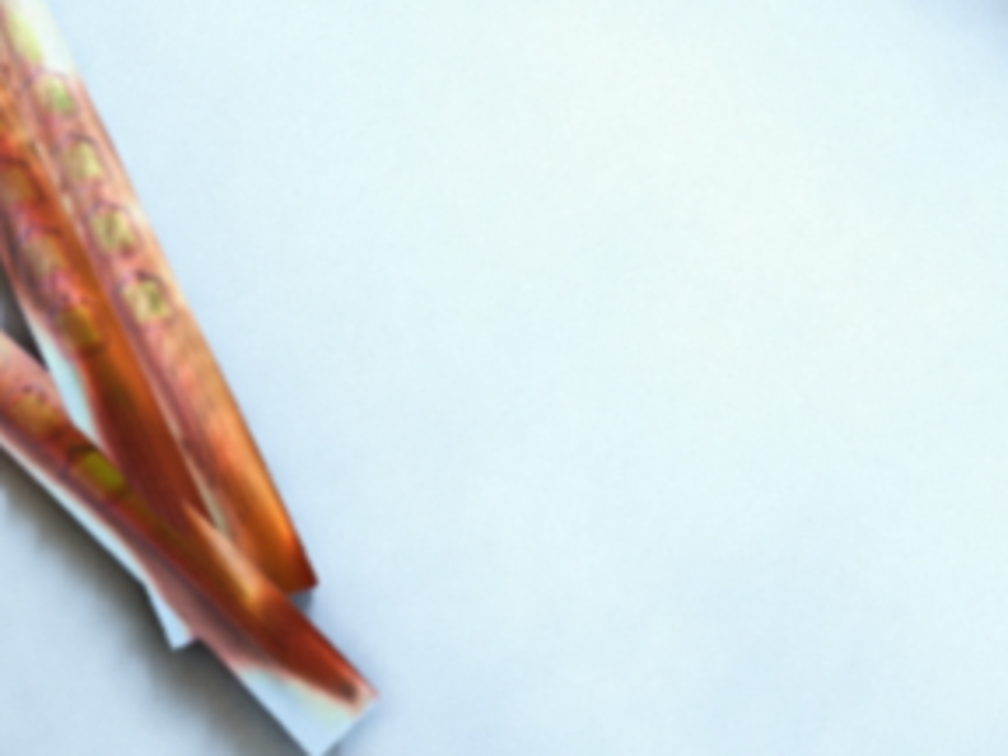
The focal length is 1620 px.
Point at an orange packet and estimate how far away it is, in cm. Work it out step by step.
Position in the image: (26, 33)
Edges: (112, 306), (174, 276)
Apparent size = √((174 - 112)² + (306 - 276)²) = 69 px
Actual size ≈ 2.1 cm
Distance from the camera = focal length × actual size / apparent size = 1620 × 2.1 / 69 = 49.3 cm
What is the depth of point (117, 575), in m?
0.448
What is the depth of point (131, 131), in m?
0.508
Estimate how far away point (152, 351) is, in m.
0.471
